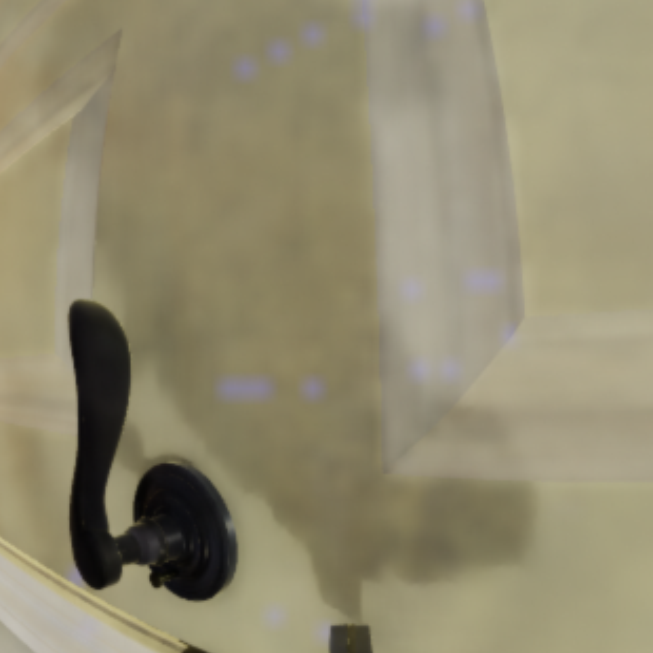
how far away is pixel (540, 333) from the camera in this shot
(Unit: centimetres) about 14.4 cm
how far away is pixel (116, 392) from the camera in this shot
(Unit: centimetres) about 17.4 cm
how far away is pixel (108, 434) from the camera in this shot
(Unit: centimetres) about 17.2 cm
how far away is pixel (310, 236) from the camera in this shot
(Unit: centimetres) about 18.6 cm
how far away is pixel (472, 180) from the camera in this shot
(Unit: centimetres) about 16.1 cm
how far away is pixel (308, 22) from the camera in this shot
(Unit: centimetres) about 19.4 cm
Compute the norm of the vector from pixel (116, 392) to pixel (472, 180). (Unit: centimetres) about 14.3 cm
What's the depth of pixel (557, 460) in this frame? (Unit: centimetres) about 13.9 cm
